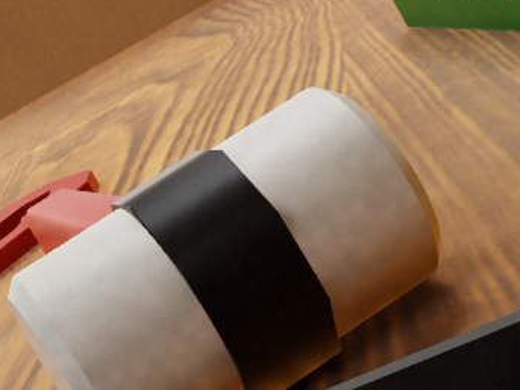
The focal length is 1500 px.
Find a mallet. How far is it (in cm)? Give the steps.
Pixel: (211, 292)
Endpoints: (32, 346), (422, 187)
Size in the image = sqrt((422 - 32)**2 + (346 - 187)**2) = 421 px
Actual size ~ 7.4 cm
Depth = focal length * actual size / size in the image = 1500 * 7.4 / 421 = 26.4 cm
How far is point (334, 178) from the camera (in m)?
0.263
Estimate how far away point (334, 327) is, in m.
0.266
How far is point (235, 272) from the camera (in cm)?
25.7
